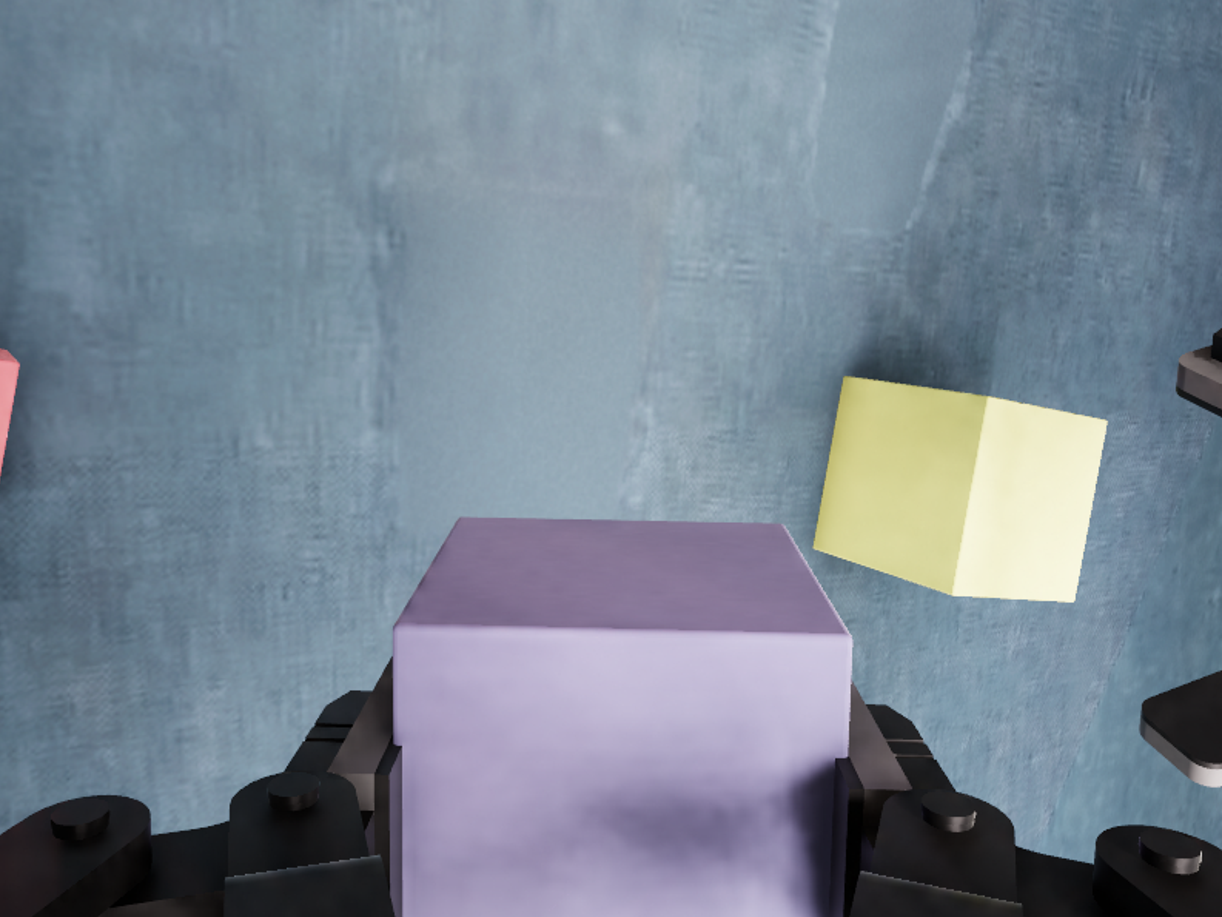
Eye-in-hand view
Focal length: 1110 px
Operator: How wide should I open the fingers to get around the yellow cube near (1020,534)? I need it in cm.
Robot: 9.7 centimeters
